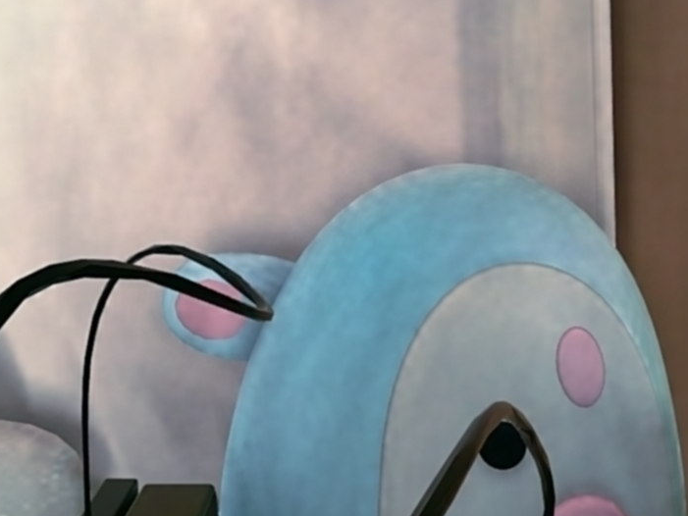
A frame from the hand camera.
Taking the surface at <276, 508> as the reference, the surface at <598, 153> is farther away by 1.2 in.
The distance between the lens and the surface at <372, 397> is 6.0 in.
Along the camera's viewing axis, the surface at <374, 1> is 8.0 in out.
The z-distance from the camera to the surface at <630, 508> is 6.0 in.
